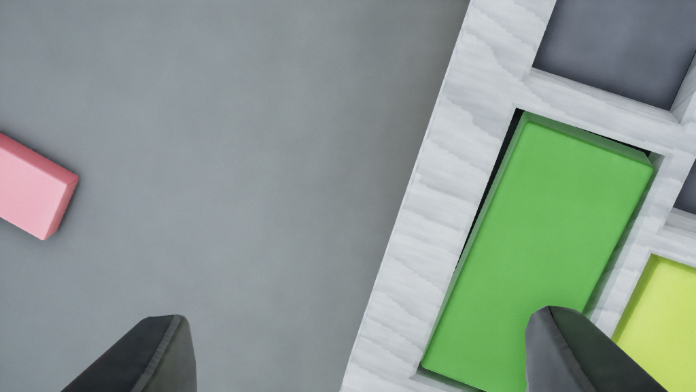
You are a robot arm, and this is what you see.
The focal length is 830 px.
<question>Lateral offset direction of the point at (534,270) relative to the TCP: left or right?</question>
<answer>Right</answer>
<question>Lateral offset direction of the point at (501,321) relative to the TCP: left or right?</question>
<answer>Right</answer>
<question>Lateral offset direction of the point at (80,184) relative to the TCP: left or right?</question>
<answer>Left</answer>
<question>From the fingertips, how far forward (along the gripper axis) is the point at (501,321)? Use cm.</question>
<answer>2.5 centimetres</answer>
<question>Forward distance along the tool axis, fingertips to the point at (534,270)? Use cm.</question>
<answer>2.6 centimetres</answer>
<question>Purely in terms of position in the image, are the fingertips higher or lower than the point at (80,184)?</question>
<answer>Lower</answer>
